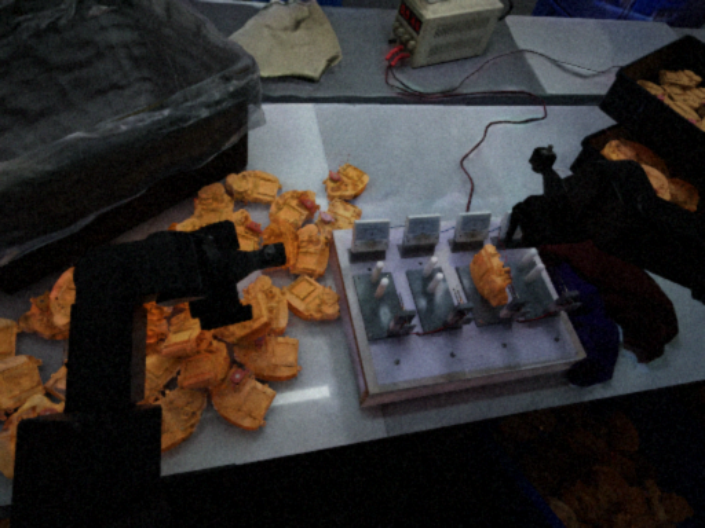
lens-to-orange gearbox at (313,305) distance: 80.6 cm
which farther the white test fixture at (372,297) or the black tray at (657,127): the black tray
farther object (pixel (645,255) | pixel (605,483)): pixel (605,483)
